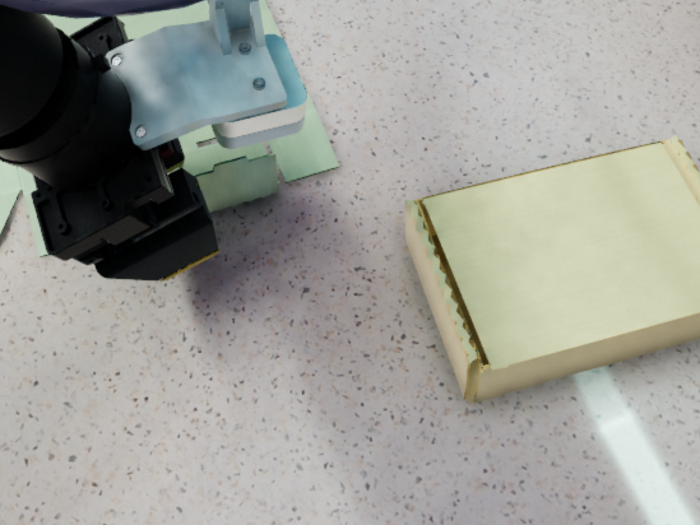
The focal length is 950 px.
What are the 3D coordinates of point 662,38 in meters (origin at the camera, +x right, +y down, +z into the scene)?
(0.204, -0.146, 0.610)

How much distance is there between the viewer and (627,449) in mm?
459

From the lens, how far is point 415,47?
60.6cm

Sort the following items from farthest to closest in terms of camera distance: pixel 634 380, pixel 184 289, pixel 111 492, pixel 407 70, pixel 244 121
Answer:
pixel 407 70
pixel 184 289
pixel 634 380
pixel 111 492
pixel 244 121

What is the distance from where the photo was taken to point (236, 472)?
0.455 metres

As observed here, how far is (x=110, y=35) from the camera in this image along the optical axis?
0.444m

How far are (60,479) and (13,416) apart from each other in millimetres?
43

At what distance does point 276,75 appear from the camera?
417mm

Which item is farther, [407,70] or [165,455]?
[407,70]

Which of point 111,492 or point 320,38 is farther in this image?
point 320,38

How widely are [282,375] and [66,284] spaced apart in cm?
12.9

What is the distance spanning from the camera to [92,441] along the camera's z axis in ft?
1.521

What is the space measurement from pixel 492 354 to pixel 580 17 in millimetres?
286

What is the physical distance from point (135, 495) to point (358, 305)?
0.147m

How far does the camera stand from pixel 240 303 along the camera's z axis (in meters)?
0.505

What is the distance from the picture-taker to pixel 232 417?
1.542ft

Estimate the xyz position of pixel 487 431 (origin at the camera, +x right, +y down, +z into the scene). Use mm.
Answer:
(68, 83, 465)
